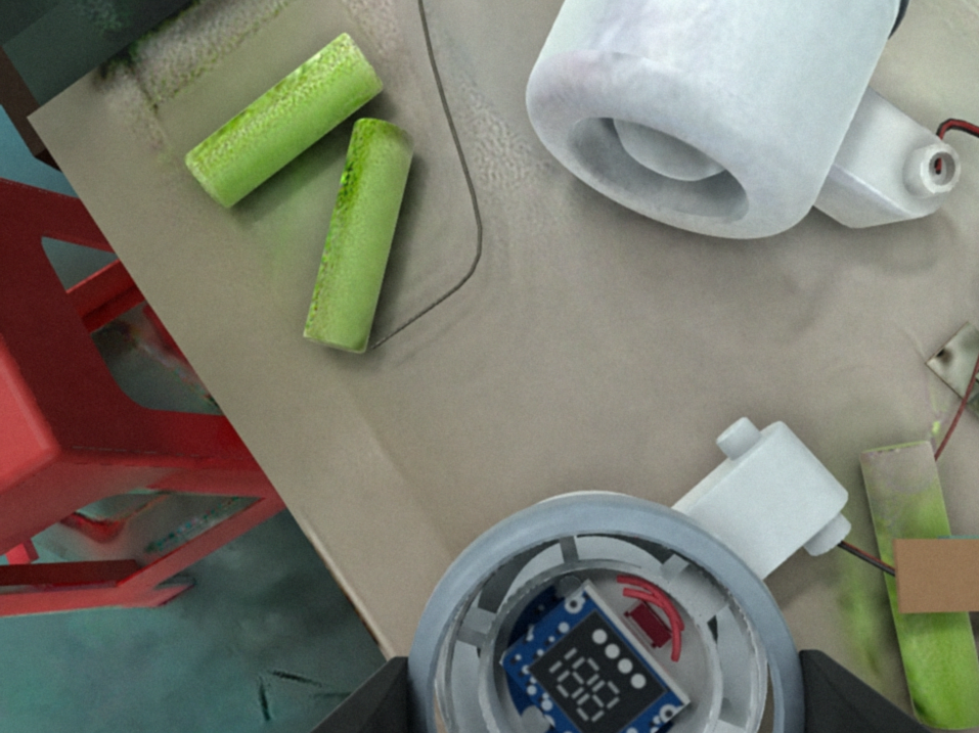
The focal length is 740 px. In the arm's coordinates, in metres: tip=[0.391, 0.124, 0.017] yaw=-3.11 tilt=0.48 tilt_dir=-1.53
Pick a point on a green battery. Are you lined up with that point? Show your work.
Green battery: pixel (235, 172)
Going straight down, the gripper lands at: (598, 666)
Error right in the image ≈ -0.080 m
Error up in the image ≈ 0.101 m
Image right, in the arm's axes = (cos(yaw), sin(yaw)) = (cos(-3.11), sin(-3.11)) = (-1.000, -0.032)
Image up, in the arm's axes = (-sin(yaw), cos(yaw)) = (0.032, -1.000)
Move = error right · image right + error up · image up = -0.080 · (-1.000, -0.032) + 0.101 · (0.032, -1.000) = (0.083, -0.098) m
Goal = tip + move = (0.391, 0.124) + (0.083, -0.098) = (0.474, 0.026) m
Distance to move = √(0.083² + (-0.098)²) = 0.128 m
Lined up (within 0.02 m)? 0.128 ≥ 0.02, so no
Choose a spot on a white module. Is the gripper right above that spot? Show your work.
White module: pixel (680, 60)
Going straight down, the gripper lands at: (598, 666)
Error right in the image ≈ 0.013 m
Error up in the image ≈ 0.097 m
Image right, in the arm's axes = (cos(yaw), sin(yaw)) = (cos(-3.11), sin(-3.11)) = (-1.000, -0.032)
Image up, in the arm's axes = (-sin(yaw), cos(yaw)) = (0.032, -1.000)
Move = error right · image right + error up · image up = 0.013 · (-1.000, -0.032) + 0.097 · (0.032, -1.000) = (-0.010, -0.097) m
Goal = tip + move = (0.391, 0.124) + (-0.010, -0.097) = (0.381, 0.027) m
Distance to move = √((-0.010)² + (-0.097)²) = 0.098 m
Lined up (within 0.02 m)? 0.098 ≥ 0.02, so no
